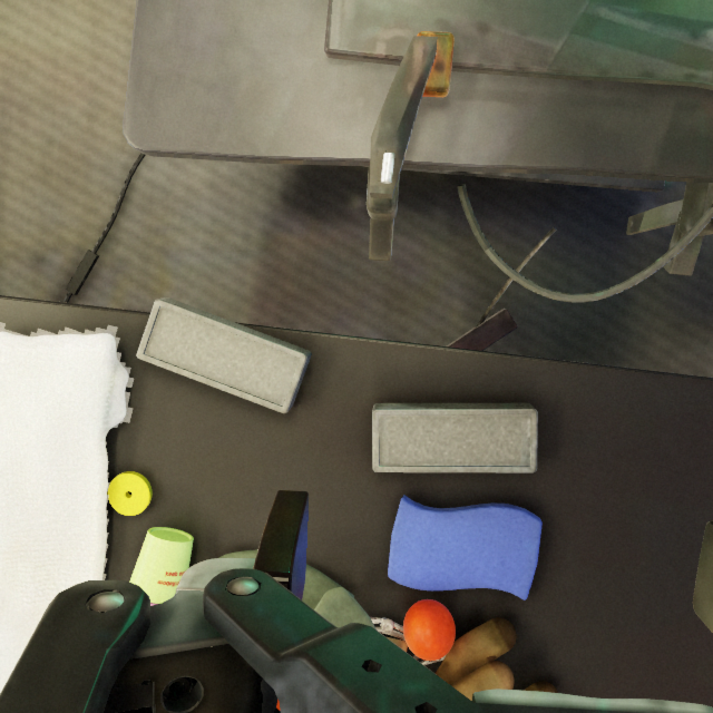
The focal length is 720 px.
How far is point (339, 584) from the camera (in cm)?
59.9
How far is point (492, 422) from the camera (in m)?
0.550
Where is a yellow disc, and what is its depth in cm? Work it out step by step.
Location: (142, 484)
Edge pixels: (114, 509), (145, 478)
Apparent size = √((145 − 114)² + (509 − 478)²) = 44 px
Actual size ≈ 3.7 cm
Depth = focal length × actual size ÷ apparent size = 720 × 3.7 ÷ 44 = 60.5 cm
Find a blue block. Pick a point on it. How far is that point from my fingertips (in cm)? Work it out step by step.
Where the fingertips would meet: pixel (492, 517), depth ≈ 16.8 cm
Blue block: pixel (511, 556), depth ≈ 56.9 cm
Ahead = object depth − fingertip depth = 56.9 − 16.8 = 40.1 cm
Right of the fingertips ≈ 9.1 cm
Down from the fingertips ≈ 12.0 cm
Straight-line distance = √(ahead² + right² + down²) = √(40.1² + 9.1² + 12.0²) = 42.8 cm
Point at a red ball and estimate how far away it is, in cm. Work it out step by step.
Location: (435, 619)
Edge pixels: (429, 599), (429, 660)
Apparent size = 660 − 599 = 61 px
Actual size ≈ 4.5 cm
Depth = focal length × actual size ÷ apparent size = 720 × 4.5 ÷ 61 = 53.1 cm
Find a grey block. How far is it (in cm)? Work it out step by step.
Location: (414, 435)
Edge pixels: (372, 437), (536, 437)
Apparent size = 536 − 372 = 164 px
Actual size ≈ 12.5 cm
Depth = focal length × actual size ÷ apparent size = 720 × 12.5 ÷ 164 = 54.9 cm
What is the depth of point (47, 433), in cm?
56.8
